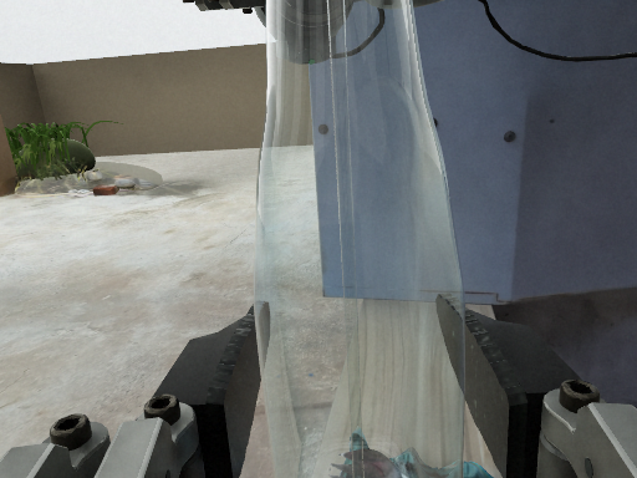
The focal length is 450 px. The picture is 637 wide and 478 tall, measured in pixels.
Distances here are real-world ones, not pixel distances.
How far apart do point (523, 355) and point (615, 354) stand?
0.962 m

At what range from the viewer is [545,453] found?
2.80 inches

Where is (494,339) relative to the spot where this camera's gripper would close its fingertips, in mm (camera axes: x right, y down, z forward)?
(27, -1, -43)

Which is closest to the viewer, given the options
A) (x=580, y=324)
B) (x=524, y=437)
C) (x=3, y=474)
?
(x=3, y=474)

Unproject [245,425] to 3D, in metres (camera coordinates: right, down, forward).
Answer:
(-0.015, 0.039, 0.094)

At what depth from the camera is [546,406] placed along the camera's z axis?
0.070 m

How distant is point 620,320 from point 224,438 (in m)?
0.967

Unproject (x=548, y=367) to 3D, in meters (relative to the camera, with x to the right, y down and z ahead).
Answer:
(0.043, 0.024, 0.083)

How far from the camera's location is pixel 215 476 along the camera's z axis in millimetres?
81

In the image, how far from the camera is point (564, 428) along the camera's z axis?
0.067 metres

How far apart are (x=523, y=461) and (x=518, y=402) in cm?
1.2

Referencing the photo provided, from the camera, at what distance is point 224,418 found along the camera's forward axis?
0.257ft

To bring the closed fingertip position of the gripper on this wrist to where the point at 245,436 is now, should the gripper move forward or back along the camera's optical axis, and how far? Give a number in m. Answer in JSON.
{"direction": "back", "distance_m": 0.045}

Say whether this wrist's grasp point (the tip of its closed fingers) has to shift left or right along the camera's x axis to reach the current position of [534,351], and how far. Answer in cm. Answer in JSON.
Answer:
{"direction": "right", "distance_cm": 3.3}

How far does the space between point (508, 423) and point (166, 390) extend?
6.1cm

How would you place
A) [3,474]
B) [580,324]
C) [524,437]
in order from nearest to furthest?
1. [3,474]
2. [524,437]
3. [580,324]

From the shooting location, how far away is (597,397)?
2.64 inches

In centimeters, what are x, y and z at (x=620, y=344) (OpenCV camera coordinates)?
(57.6, 20.1, 85.7)

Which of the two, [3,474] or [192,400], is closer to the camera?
[3,474]

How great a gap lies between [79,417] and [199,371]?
24 millimetres

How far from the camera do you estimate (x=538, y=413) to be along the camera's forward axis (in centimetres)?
7.7

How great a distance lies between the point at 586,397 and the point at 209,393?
0.060 meters

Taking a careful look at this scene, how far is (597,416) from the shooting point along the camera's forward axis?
57 millimetres

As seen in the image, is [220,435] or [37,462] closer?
[37,462]

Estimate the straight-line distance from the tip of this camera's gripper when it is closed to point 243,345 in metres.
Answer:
0.051

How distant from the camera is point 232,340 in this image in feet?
0.317

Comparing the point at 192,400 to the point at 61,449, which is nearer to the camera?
the point at 61,449
